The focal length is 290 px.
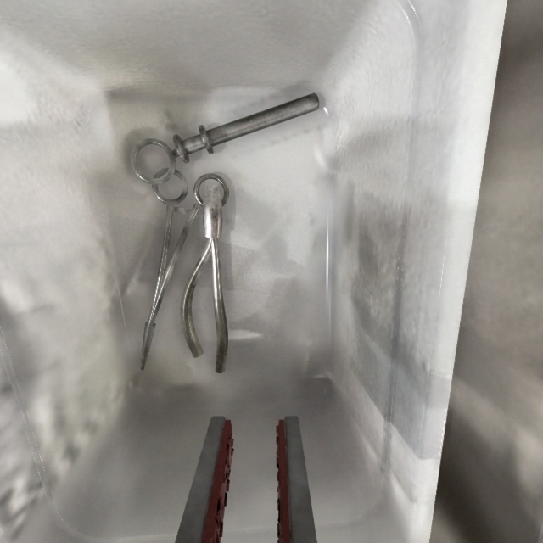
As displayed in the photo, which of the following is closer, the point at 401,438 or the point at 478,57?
the point at 478,57

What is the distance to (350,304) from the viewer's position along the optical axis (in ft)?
0.628

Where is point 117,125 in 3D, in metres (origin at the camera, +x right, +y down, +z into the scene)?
(-0.102, -0.097, 0.194)

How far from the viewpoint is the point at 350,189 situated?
7.05 inches

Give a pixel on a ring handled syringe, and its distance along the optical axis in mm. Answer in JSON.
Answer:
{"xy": [231, 133], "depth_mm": 187}

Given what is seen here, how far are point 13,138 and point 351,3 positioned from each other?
16.3cm

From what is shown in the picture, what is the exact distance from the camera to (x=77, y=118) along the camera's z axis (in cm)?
18.4

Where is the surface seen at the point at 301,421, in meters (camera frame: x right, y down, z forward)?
(0.025, 0.123, 0.240)

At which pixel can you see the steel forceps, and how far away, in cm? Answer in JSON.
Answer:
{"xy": [215, 223], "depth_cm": 19.9}

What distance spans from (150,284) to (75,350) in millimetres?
65

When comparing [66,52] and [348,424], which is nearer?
[66,52]

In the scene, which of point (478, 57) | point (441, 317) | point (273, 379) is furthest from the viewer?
point (273, 379)

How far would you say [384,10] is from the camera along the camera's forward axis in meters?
0.111

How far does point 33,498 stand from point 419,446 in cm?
19.2

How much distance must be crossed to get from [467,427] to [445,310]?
10.7 centimetres

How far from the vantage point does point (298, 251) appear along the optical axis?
8.69 inches

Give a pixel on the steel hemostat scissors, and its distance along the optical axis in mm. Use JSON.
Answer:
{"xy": [148, 339], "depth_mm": 228}

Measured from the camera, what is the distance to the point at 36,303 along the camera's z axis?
0.494 ft

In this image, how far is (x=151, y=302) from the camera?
0.226m

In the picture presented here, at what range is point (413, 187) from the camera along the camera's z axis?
4.73 inches
